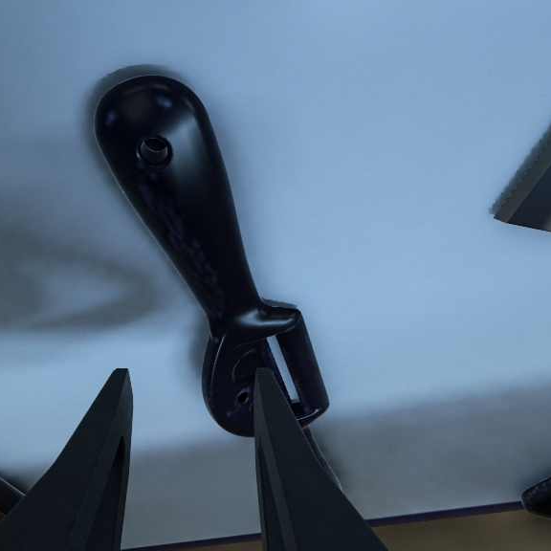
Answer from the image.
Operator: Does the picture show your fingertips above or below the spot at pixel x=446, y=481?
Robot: above
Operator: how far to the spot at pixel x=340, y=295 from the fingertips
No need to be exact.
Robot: around 2 inches
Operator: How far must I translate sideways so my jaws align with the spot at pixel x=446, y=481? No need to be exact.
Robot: right: 4 inches
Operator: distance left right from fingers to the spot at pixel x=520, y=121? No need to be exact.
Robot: right: 3 inches
